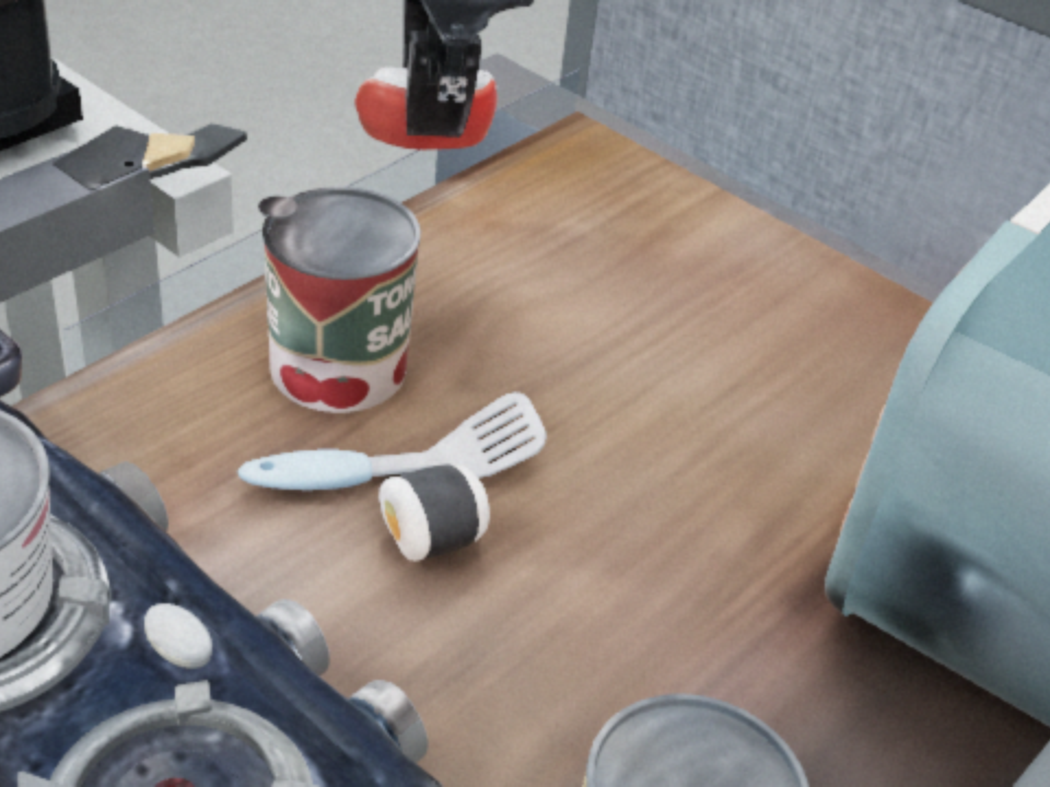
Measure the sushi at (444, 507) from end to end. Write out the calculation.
Physical span ~ 3.8 cm
Edges: (387, 525), (485, 495)
Span in the image = sqrt((485 - 387)**2 + (525 - 495)**2) = 102 px
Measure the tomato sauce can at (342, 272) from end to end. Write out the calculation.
Physical span ~ 9.4 cm
Edges: (336, 186), (353, 410)
Span in the image = sqrt((353 - 336)**2 + (410 - 186)**2) = 225 px
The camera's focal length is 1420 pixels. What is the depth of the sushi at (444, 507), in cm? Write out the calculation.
Distance = focal length * physical span / span in the image = 1420 * 3.8 / 102 = 52.9 cm
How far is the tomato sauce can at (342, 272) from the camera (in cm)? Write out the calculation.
Distance = focal length * physical span / span in the image = 1420 * 9.4 / 225 = 59.3 cm
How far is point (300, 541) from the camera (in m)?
0.542
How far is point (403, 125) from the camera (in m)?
0.618
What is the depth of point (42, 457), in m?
0.418
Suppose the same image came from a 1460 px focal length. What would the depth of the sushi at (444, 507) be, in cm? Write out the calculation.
Distance = focal length * physical span / span in the image = 1460 * 3.8 / 102 = 54.4 cm
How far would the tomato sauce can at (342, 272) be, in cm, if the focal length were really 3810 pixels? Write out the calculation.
Distance = focal length * physical span / span in the image = 3810 * 9.4 / 225 = 159.2 cm
